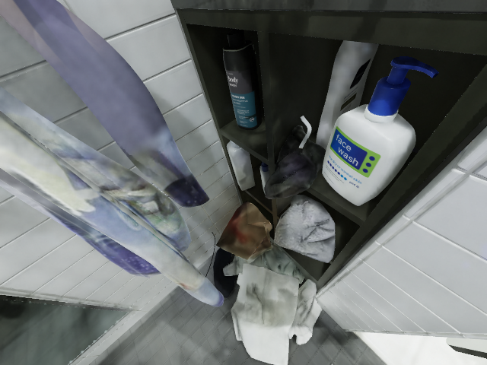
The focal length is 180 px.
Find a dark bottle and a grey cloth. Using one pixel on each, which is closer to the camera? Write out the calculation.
Dark bottle: pixel (240, 79), depth ≈ 37.9 cm
Grey cloth: pixel (305, 233), depth ≈ 48.4 cm
Compare the depths: 37.9 < 48.4
Closer to the camera: dark bottle
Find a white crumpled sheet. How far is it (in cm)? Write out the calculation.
Pixel: (261, 331)
Opposite edges: (230, 309), (293, 319)
Apparent size = sqrt((293 - 230)^2 + (319 - 309)^2) = 64 px
Real size ≈ 24.7 cm
Depth = focal length * real size / apparent size = 180 * 24.7 / 64 = 69.5 cm
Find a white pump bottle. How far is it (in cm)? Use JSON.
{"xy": [386, 143], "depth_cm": 21.1}
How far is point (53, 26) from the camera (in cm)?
21.2
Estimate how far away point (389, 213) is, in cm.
24.6
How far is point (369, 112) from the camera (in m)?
0.22
